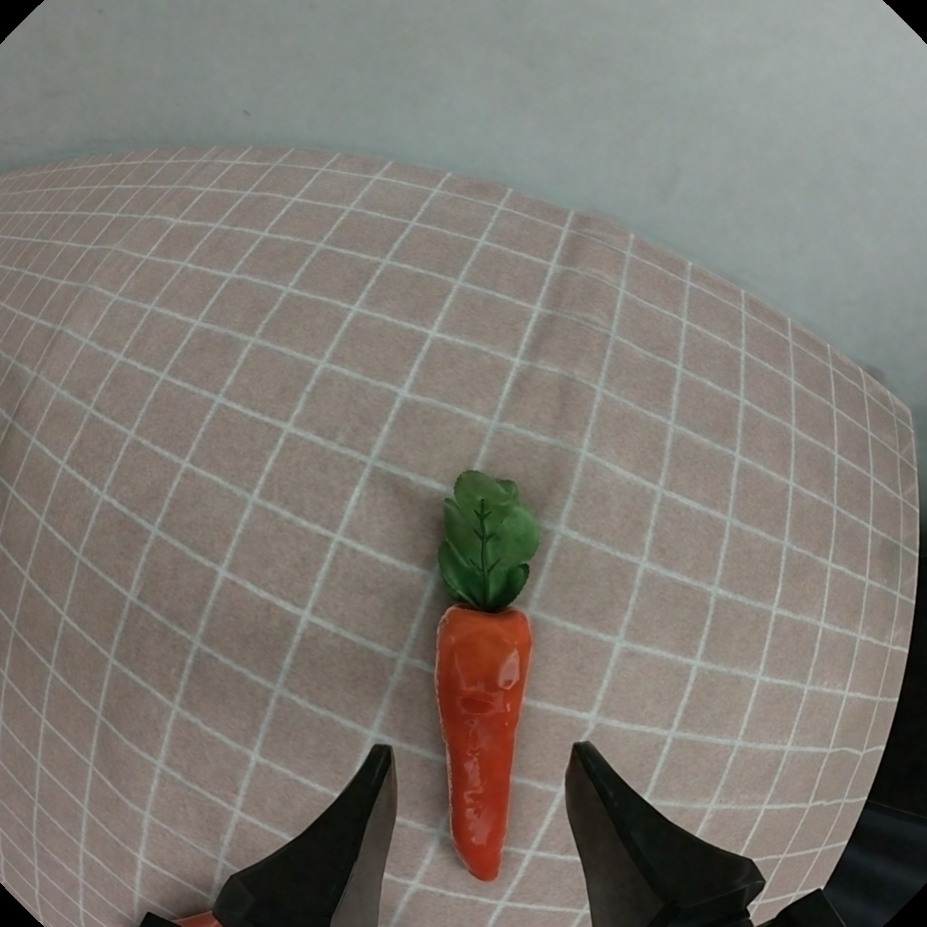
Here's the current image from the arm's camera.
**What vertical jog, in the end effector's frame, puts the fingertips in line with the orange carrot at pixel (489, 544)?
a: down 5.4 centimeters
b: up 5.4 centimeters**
b

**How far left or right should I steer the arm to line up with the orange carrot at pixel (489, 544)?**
right 0.4 centimeters

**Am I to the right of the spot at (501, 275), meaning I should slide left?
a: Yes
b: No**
b

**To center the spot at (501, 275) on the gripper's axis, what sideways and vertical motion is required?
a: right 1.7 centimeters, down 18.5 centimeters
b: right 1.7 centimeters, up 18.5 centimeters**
b

